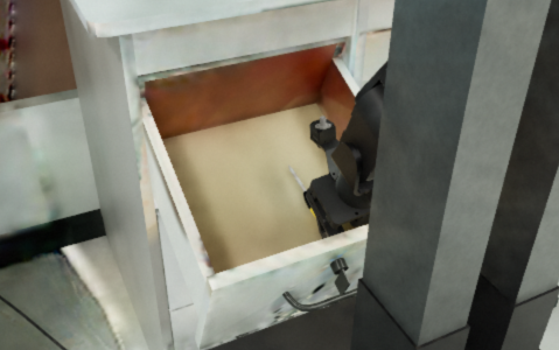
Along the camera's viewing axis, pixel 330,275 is 73 centimetres out.
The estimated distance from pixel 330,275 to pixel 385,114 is 35 centimetres.
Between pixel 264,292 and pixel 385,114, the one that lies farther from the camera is pixel 264,292.
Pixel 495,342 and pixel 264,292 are 25 centimetres apart.
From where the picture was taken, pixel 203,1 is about 67 centimetres away.
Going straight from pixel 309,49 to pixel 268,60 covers 6 centimetres.
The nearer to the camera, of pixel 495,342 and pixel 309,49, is pixel 495,342.
